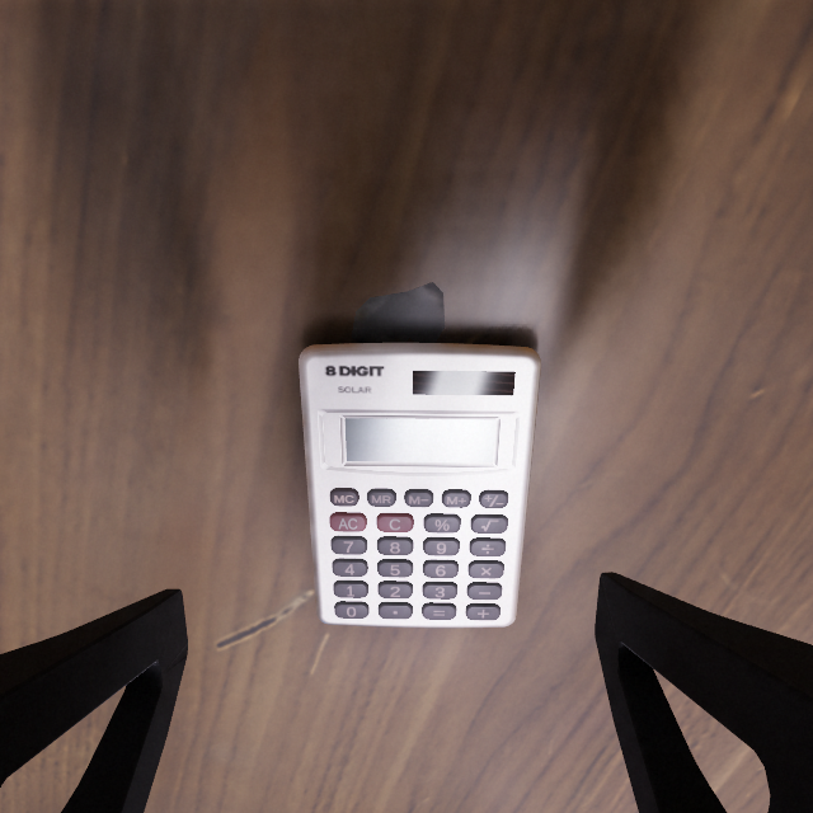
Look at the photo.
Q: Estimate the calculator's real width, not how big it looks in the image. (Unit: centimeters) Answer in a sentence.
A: The width of the calculator is 5.7 cm.
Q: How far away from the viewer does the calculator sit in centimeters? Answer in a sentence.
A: The camera sees the calculator at a depth of 19.1 cm.
